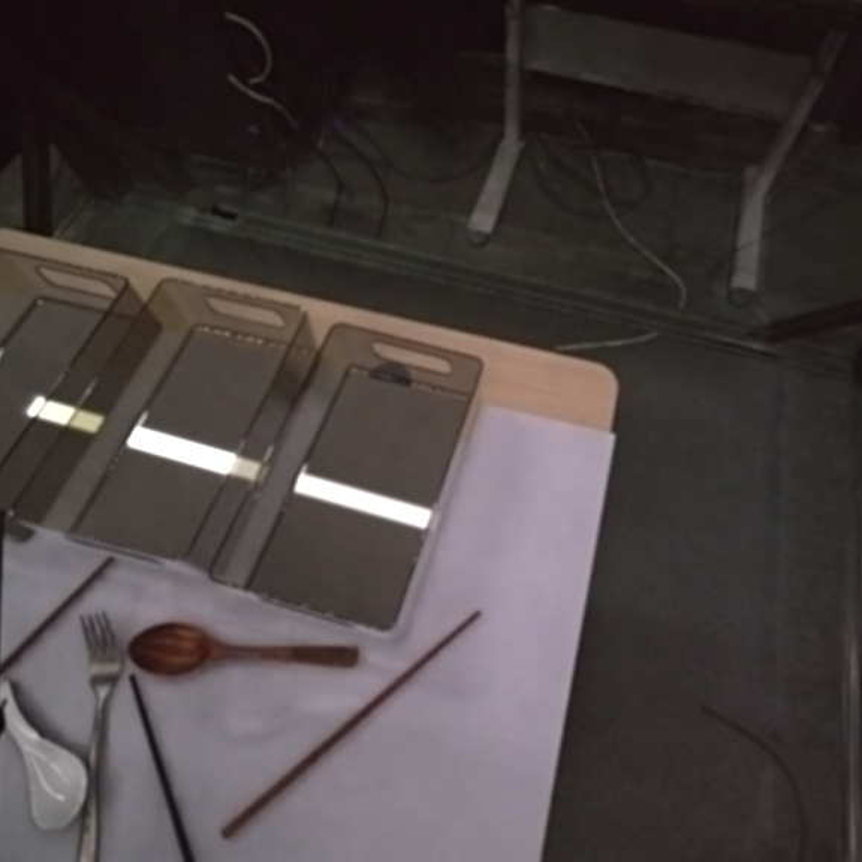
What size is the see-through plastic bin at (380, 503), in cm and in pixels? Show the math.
Real size ≈ 26.9 cm
Opposite edges: (302, 616), (395, 335)
Apparent size = √((395 − 302)² + (616 − 335)²) = 296 px
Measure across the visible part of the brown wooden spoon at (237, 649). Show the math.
Real size ≈ 18.8 cm
Opposite edges: (127, 649), (359, 649)
Apparent size = 359 − 127 = 232 px
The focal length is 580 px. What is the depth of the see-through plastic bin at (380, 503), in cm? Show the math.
Depth = focal length × real size / apparent size = 580 × 26.9 / 296 = 52.7 cm
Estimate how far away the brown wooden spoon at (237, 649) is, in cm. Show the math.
Depth = focal length × real size / apparent size = 580 × 18.8 / 232 = 47.0 cm
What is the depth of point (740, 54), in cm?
131.3
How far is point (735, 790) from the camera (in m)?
1.006
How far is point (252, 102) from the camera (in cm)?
138.3
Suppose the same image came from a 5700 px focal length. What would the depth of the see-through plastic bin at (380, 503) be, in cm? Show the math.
Depth = focal length × real size / apparent size = 5700 × 26.9 / 296 = 518.0 cm
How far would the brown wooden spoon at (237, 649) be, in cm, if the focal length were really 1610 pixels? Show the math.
Depth = focal length × real size / apparent size = 1610 × 18.8 / 232 = 130.5 cm
